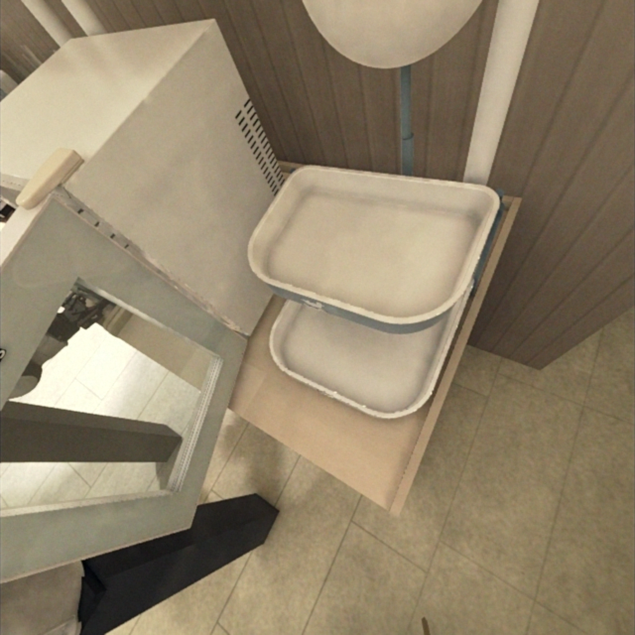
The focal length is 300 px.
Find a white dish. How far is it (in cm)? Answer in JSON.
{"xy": [308, 245], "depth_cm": 52.4}
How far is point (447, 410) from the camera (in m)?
1.34
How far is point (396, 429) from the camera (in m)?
0.56
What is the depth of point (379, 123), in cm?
66.7
